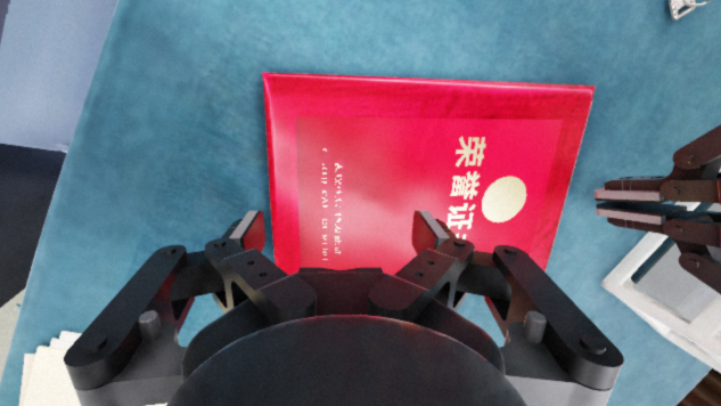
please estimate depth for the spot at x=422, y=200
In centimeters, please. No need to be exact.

~21 centimeters.

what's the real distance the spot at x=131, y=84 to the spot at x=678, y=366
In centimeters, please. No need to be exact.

~62 centimeters.

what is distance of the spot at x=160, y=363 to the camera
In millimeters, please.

~75 millimeters.

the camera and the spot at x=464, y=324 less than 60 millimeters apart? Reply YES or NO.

NO.

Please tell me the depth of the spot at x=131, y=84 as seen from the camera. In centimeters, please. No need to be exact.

~15 centimeters.

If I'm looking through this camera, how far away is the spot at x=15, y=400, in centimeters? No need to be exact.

~18 centimeters.

